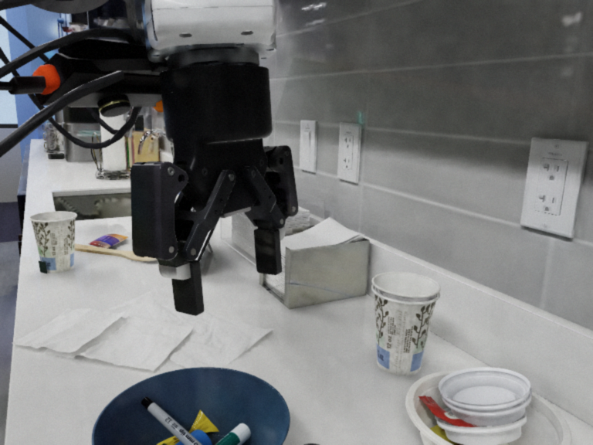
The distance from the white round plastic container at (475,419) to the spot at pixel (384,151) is 512 millimetres.
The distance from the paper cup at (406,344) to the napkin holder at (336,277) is 264 millimetres.
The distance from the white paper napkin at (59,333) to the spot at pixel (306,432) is 416 millimetres.
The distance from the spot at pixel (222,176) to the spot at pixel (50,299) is 684 millimetres.
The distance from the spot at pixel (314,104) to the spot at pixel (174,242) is 838 millimetres.
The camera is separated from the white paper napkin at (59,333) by 719 millimetres.
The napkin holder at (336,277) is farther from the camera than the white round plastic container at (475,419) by 394 millimetres.
